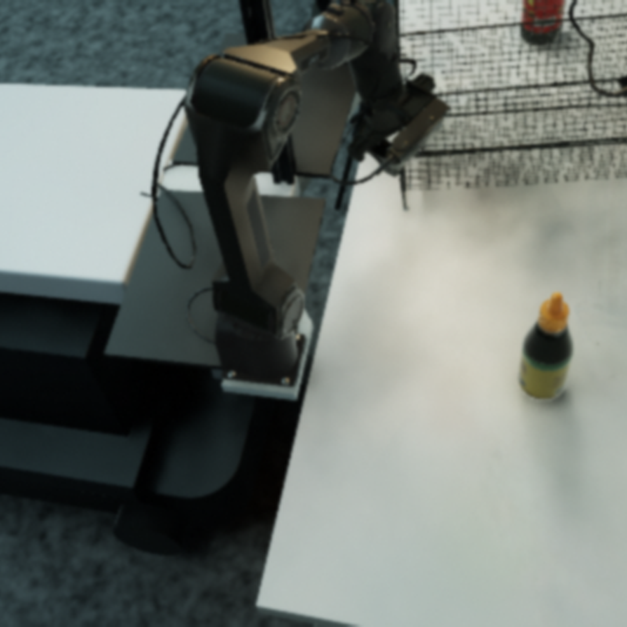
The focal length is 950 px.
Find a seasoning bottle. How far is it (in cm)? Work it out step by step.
Position in the image: (556, 354)
Edge pixels: (521, 357), (570, 365)
Size in pixels = √((570 - 521)² + (365 - 357)²) = 50 px
Actual size ≈ 5.5 cm
Depth = focal length × actual size / size in pixels = 950 × 5.5 / 50 = 104.5 cm
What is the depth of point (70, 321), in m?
1.62
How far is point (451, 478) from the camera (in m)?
1.10
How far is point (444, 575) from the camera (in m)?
1.03
